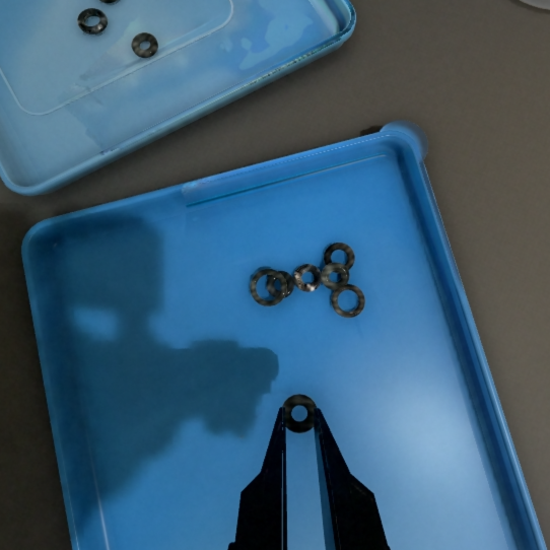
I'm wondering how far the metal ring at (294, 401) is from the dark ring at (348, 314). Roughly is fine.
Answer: About 5 cm, straight-line.
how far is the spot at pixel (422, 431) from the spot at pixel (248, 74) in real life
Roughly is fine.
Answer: 21 cm
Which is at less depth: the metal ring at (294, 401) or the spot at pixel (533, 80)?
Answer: Going with the metal ring at (294, 401).
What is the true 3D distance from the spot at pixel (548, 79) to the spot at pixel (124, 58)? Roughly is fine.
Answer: About 24 cm, straight-line.
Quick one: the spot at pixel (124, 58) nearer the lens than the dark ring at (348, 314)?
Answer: no
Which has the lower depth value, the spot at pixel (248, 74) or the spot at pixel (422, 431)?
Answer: Should be the spot at pixel (422, 431).
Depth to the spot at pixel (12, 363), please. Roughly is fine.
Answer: It's roughly 14 cm from the lens.
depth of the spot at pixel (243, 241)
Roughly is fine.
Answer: Close to 15 cm.
